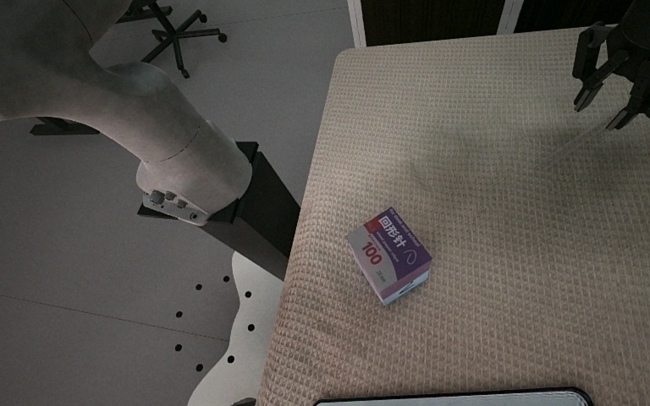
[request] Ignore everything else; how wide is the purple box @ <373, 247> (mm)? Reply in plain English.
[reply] The real width of the purple box @ <373, 247> is roughly 66 mm.
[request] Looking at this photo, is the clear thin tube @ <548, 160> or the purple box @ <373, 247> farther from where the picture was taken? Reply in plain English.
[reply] Of the clear thin tube @ <548, 160> and the purple box @ <373, 247>, the one farther from the camera is the clear thin tube.
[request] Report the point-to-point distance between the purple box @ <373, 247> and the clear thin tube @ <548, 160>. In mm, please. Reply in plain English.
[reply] distance from the purple box @ <373, 247> to the clear thin tube @ <548, 160> is roughly 303 mm
